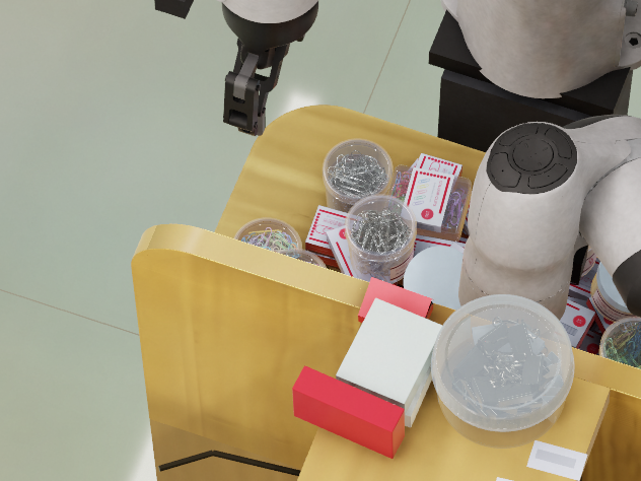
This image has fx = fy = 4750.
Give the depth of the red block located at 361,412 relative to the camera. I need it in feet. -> Approximately 11.8 ft.
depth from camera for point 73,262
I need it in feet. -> Approximately 16.9 ft.
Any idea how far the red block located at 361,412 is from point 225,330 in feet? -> I'd say 0.8 ft.
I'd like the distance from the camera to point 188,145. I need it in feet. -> Approximately 17.1 ft.
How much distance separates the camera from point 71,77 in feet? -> I'd say 17.2 ft.
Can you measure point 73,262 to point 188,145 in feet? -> ~0.6 ft
